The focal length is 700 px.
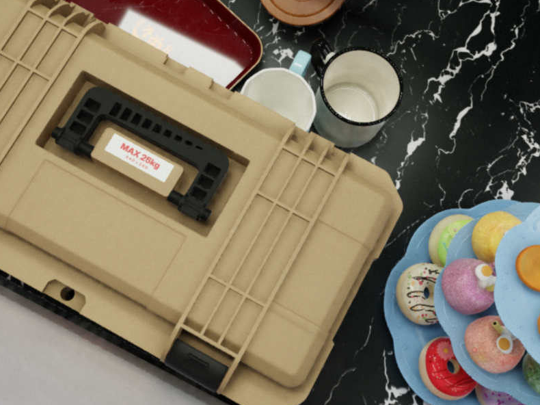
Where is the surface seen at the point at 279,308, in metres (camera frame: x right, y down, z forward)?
(0.008, 0.088, 0.579)

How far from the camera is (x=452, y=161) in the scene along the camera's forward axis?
851mm

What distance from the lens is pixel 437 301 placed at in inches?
27.42

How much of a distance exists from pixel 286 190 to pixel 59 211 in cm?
19.3

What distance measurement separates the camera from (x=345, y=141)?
2.665ft

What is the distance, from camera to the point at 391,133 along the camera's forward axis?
2.798ft

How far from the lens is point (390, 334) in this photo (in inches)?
31.47

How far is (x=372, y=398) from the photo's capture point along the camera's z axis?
782 millimetres

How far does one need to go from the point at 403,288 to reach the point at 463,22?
0.35 meters

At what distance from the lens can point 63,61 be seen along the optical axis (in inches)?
23.97

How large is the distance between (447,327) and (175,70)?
0.36m

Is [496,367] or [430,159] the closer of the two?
[496,367]

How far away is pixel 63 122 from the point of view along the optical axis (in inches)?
24.31

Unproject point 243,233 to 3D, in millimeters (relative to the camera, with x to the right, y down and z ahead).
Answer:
(-23, 26, 591)

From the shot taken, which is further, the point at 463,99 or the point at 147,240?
the point at 463,99

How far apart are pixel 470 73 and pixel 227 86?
0.990ft

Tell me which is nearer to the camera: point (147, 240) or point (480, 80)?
point (147, 240)
